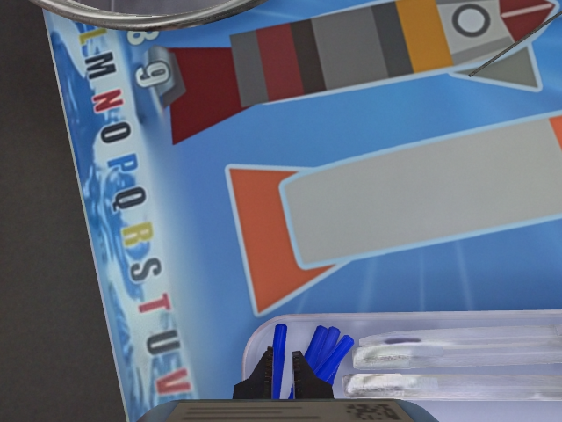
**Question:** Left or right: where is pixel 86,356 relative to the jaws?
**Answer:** left

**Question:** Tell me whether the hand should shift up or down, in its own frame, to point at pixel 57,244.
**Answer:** down

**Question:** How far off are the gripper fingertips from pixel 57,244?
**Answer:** approx. 353 millimeters

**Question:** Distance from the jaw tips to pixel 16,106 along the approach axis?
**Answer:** approx. 307 millimeters

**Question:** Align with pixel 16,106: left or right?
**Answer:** left

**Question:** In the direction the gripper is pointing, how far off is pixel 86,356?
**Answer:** approx. 212 millimeters

